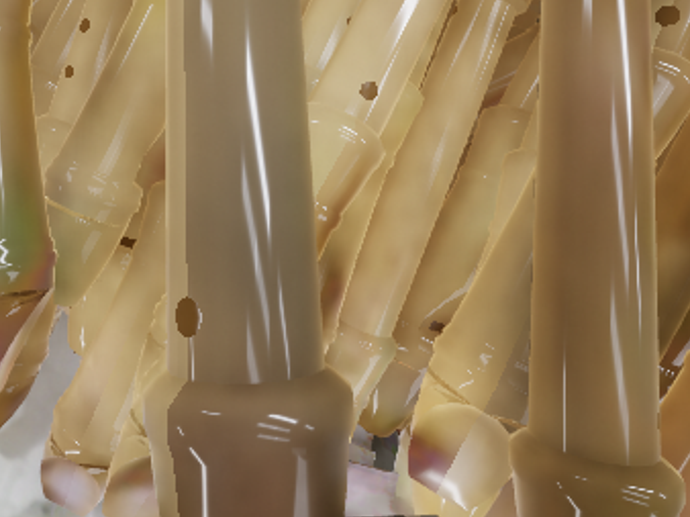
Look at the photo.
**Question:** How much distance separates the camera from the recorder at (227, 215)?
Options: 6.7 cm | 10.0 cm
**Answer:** 6.7 cm

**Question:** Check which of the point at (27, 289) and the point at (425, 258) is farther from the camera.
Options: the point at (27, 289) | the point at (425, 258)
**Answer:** the point at (425, 258)

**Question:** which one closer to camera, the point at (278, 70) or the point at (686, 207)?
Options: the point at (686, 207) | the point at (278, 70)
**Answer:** the point at (278, 70)

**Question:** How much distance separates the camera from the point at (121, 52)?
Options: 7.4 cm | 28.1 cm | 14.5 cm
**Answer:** 14.5 cm

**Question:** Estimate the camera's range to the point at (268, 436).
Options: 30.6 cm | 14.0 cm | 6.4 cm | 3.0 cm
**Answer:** 6.4 cm

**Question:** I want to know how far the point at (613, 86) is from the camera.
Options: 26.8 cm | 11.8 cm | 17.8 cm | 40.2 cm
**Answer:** 11.8 cm

